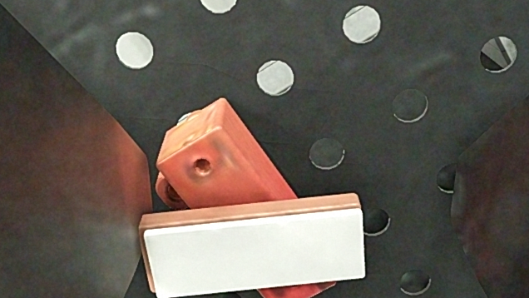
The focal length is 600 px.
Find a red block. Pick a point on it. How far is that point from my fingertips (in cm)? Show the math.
Where the fingertips would meet: pixel (301, 185), depth ≈ 9.3 cm
Red block: pixel (312, 223), depth ≈ 8.4 cm
Ahead = object depth - fingertip depth = 8.4 - 9.3 = -0.9 cm
Right of the fingertips ≈ 0.1 cm
Down from the fingertips ≈ 0.4 cm
Total distance = sqrt(ahead^2 + right^2 + down^2) = sqrt((-0.9)^2 + 0.1^2 + 0.4^2) = 1.0 cm
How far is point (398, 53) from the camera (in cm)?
9.4
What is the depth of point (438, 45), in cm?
9.4
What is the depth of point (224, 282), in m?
0.088
